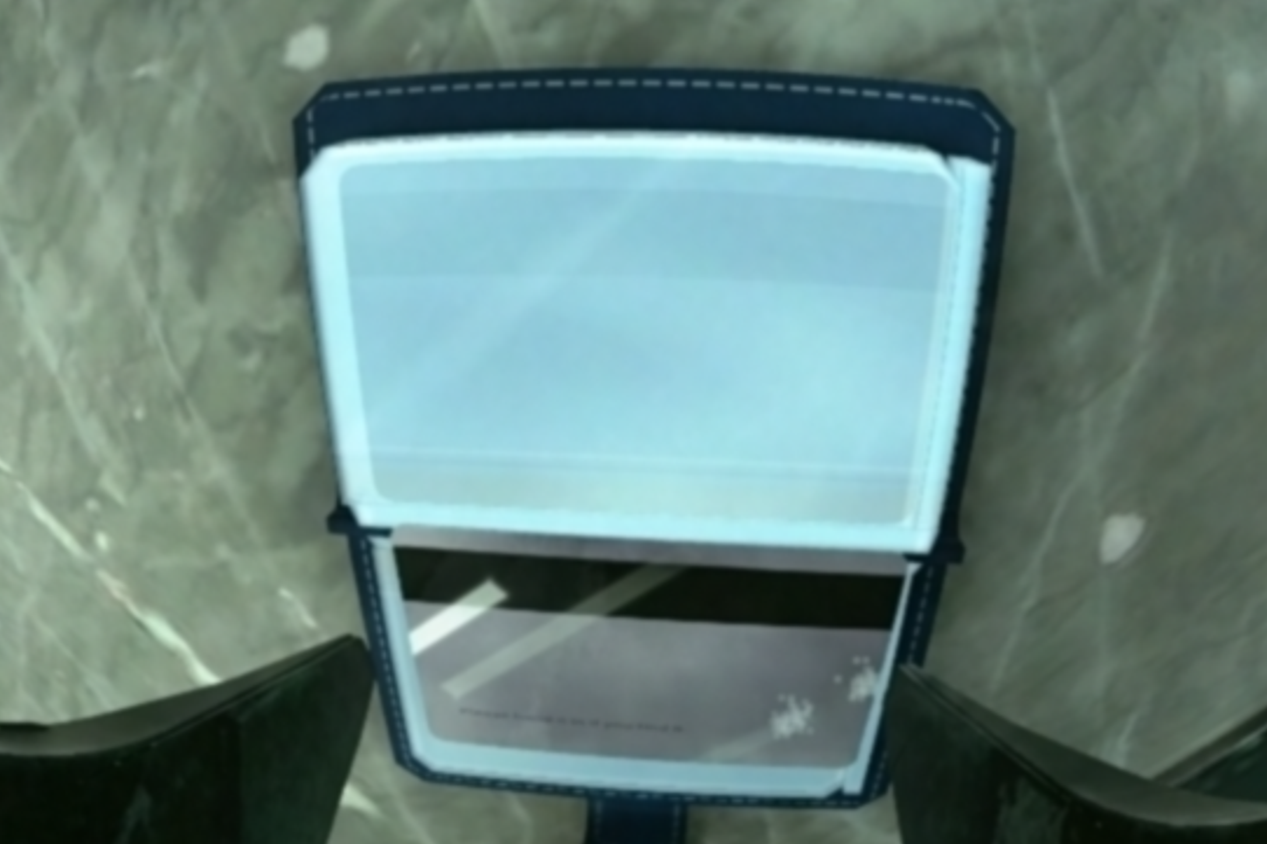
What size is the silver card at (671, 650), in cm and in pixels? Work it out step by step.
Real size: about 8.5 cm
Edges: (409, 637), (883, 662)
Apparent size = sqrt((883 - 409)^2 + (662 - 637)^2) = 475 px
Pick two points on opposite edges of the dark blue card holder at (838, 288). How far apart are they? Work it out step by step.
Real size: about 10.7 cm
Edges: (327, 527), (958, 527)
Apparent size = 958 - 327 = 631 px
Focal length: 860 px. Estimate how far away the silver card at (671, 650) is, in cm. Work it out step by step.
Distance = focal length * real size / apparent size = 860 * 8.5 / 475 = 15.4 cm
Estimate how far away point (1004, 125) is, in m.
0.108
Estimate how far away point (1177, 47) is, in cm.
10.0
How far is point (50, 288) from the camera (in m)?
0.137
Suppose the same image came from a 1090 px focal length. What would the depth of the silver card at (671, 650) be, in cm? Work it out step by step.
Distance = focal length * real size / apparent size = 1090 * 8.5 / 475 = 19.5 cm
